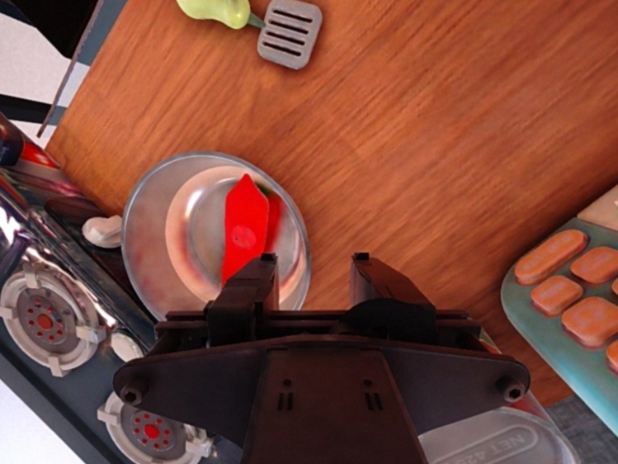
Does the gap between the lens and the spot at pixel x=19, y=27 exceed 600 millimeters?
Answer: yep
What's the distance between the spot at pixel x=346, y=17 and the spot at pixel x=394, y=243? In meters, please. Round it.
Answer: 0.14 meters
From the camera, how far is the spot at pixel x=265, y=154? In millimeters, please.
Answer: 187 millimeters
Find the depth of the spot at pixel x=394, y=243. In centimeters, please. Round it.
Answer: 18 centimeters
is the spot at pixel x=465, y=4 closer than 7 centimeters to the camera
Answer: nope
